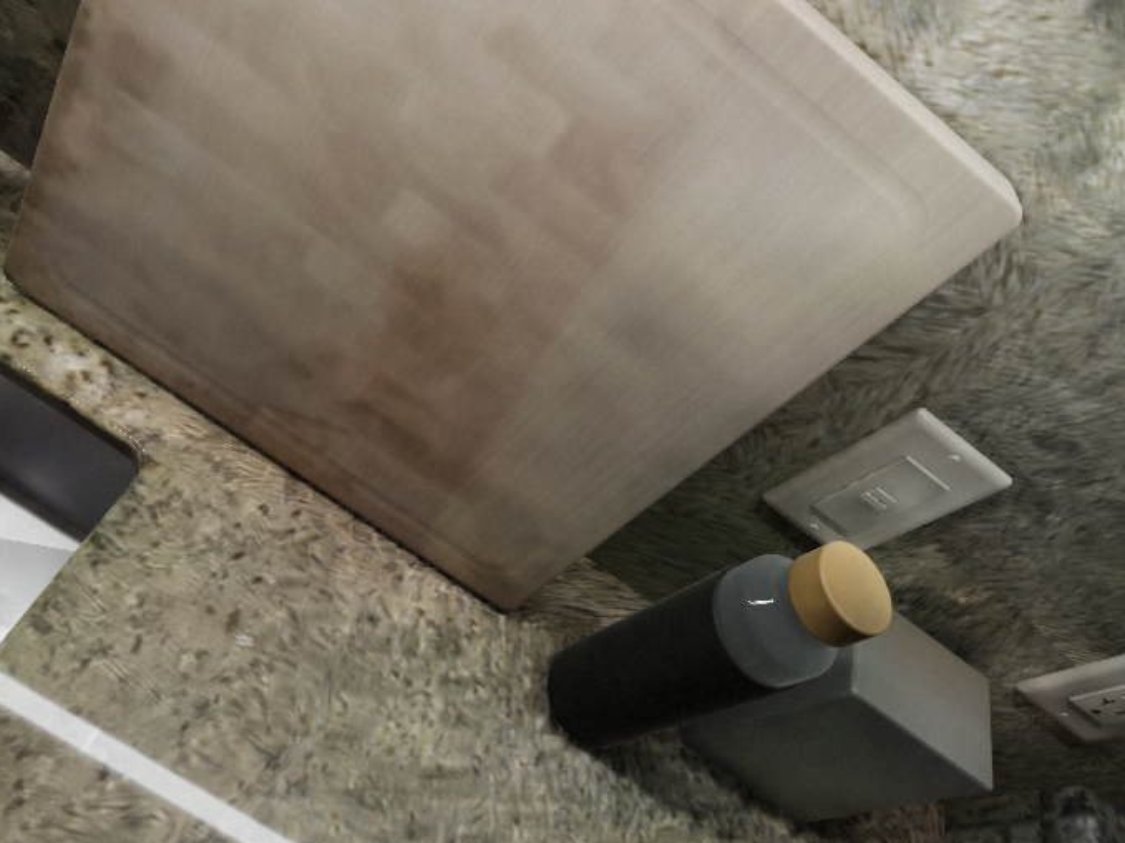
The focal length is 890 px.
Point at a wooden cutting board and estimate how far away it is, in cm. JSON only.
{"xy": [717, 211], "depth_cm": 38.7}
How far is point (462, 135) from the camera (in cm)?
39.6
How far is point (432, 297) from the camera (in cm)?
45.4
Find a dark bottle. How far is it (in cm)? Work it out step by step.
Location: (696, 669)
Edge pixels: (657, 601), (711, 715)
Size in the image = √((711 - 657)² + (715 - 601)²) = 126 px
True size ≈ 6.8 cm
Depth = focal length × true size / size in the image = 890 × 6.8 / 126 = 48.0 cm
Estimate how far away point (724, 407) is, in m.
0.447
